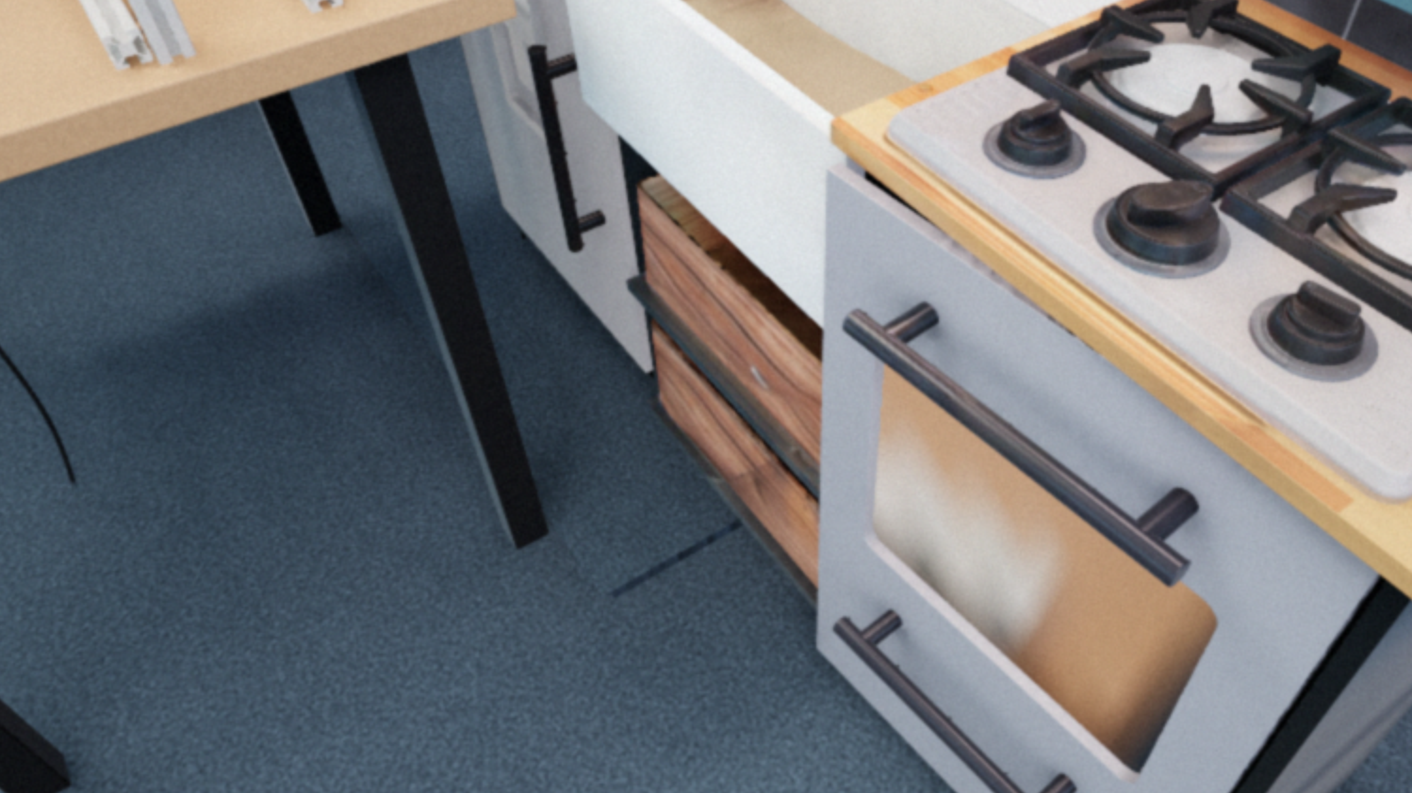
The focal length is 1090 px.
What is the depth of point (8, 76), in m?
0.611
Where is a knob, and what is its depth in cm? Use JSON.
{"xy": [1169, 208], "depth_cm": 47.6}
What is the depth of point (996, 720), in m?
0.752
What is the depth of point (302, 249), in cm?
137.3
